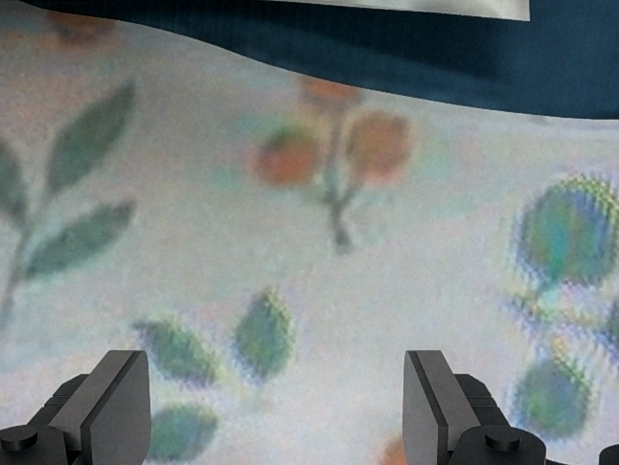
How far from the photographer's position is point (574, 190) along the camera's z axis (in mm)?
222

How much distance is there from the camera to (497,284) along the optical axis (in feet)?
0.713

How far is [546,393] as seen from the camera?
0.211 m

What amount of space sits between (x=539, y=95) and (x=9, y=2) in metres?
0.173

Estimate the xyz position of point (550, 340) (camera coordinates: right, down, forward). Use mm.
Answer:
(70, 31, 213)

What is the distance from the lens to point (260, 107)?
0.231 meters

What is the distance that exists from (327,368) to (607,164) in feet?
0.342

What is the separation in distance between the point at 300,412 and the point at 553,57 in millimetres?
134

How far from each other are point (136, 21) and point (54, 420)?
0.525ft

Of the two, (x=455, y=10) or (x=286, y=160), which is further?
(x=286, y=160)

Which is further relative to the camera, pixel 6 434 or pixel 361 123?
pixel 361 123

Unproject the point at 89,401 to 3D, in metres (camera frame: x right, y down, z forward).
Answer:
(-0.036, 0.028, 0.121)

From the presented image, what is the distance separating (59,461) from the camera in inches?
3.91

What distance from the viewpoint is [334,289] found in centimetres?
21.9

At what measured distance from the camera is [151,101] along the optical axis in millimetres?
234

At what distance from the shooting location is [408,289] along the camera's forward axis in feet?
0.716

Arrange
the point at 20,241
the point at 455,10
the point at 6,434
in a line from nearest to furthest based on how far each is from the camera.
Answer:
the point at 6,434 → the point at 455,10 → the point at 20,241

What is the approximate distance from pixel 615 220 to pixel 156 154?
5.54 inches

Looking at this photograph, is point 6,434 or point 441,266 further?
point 441,266

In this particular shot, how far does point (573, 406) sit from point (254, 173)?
0.116 metres

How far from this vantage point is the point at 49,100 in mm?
235

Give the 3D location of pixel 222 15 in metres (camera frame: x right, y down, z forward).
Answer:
(-0.028, -0.070, 0.239)

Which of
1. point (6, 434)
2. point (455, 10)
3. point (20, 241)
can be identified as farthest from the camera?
point (20, 241)
